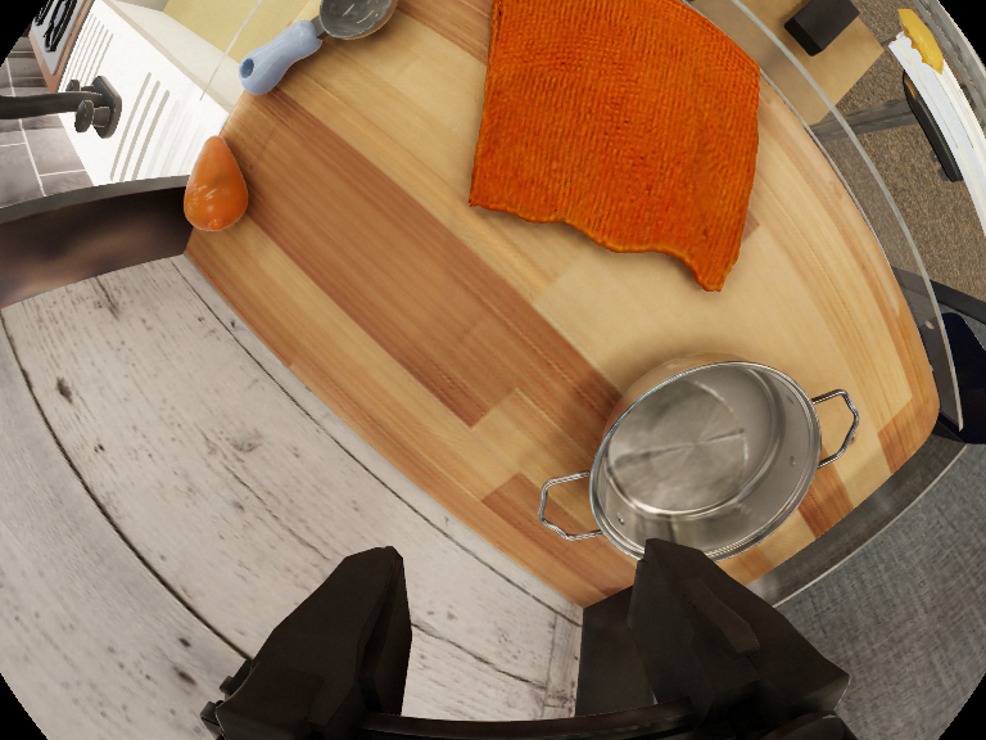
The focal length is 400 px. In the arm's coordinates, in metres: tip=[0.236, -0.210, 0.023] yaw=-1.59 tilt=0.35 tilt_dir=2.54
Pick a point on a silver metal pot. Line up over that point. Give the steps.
Silver metal pot: pixel (731, 484)
Spot straight below the gripper: (553, 406)
Error right in the image ≈ 0.091 m
Error up in the image ≈ -0.035 m
Image right, in the arm's axes = (cos(yaw), sin(yaw)) = (cos(-1.59), sin(-1.59)) = (-0.019, -1.000)
Image up, in the arm's axes = (-sin(yaw), cos(yaw)) = (1.000, -0.019)
Move = error right · image right + error up · image up = 0.091 · (-0.019, -1.000) + (-0.035) · (1.000, -0.019) = (-0.037, -0.090) m
Goal = tip + move = (0.236, -0.210) + (-0.037, -0.090) = (0.199, -0.300) m
Distance to move = √((-0.037)² + (-0.090)²) = 0.097 m
Lined up before moving (within 0.02 m)? 0.097 ≥ 0.02, so no
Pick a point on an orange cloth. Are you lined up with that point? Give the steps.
Orange cloth: pixel (574, 145)
Spot straight below the gripper: (553, 406)
Error right in the image ≈ 0.004 m
Error up in the image ≈ 0.102 m
Image right, in the arm's axes = (cos(yaw), sin(yaw)) = (cos(-1.59), sin(-1.59)) = (-0.019, -1.000)
Image up, in the arm's axes = (-sin(yaw), cos(yaw)) = (1.000, -0.019)
Move = error right · image right + error up · image up = 0.004 · (-0.019, -1.000) + 0.102 · (1.000, -0.019) = (0.102, -0.006) m
Goal = tip + move = (0.236, -0.210) + (0.102, -0.006) = (0.338, -0.216) m
Distance to move = √(0.102² + (-0.006)²) = 0.102 m
Lined up (within 0.02 m)? 0.102 ≥ 0.02, so no
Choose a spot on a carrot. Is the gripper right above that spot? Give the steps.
Carrot: pixel (215, 170)
Spot straight below the gripper: (553, 406)
Error right in the image ≈ -0.146 m
Error up in the image ≈ 0.109 m
Image right, in the arm's axes = (cos(yaw), sin(yaw)) = (cos(-1.59), sin(-1.59)) = (-0.019, -1.000)
Image up, in the arm's axes = (-sin(yaw), cos(yaw)) = (1.000, -0.019)
Move = error right · image right + error up · image up = -0.146 · (-0.019, -1.000) + 0.109 · (1.000, -0.019) = (0.112, 0.144) m
Goal = tip + move = (0.236, -0.210) + (0.112, 0.144) = (0.348, -0.066) m
Distance to move = √(0.112² + 0.144²) = 0.182 m
Lined up (within 0.02 m)? 0.182 ≥ 0.02, so no
